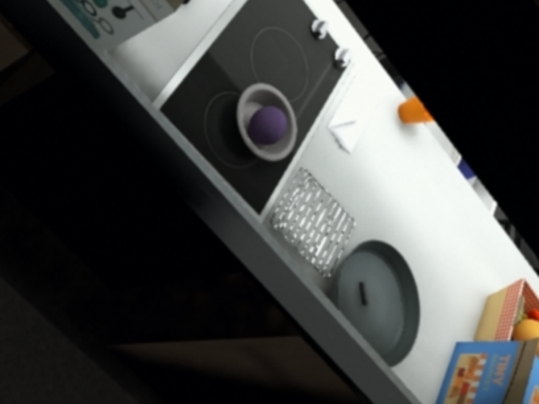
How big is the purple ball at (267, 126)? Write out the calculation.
True size ~ 7.1 cm
Endpoints: (267, 106), (267, 145)
Apparent size = 145 - 106 = 39 px
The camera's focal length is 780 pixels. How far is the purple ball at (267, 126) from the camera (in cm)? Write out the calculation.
Depth = focal length * true size / apparent size = 780 * 7.1 / 39 = 142.0 cm
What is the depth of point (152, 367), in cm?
198.0
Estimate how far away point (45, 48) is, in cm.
123.1
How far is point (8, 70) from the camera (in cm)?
214.7
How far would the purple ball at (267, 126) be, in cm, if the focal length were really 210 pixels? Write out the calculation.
Depth = focal length * true size / apparent size = 210 * 7.1 / 39 = 38.2 cm
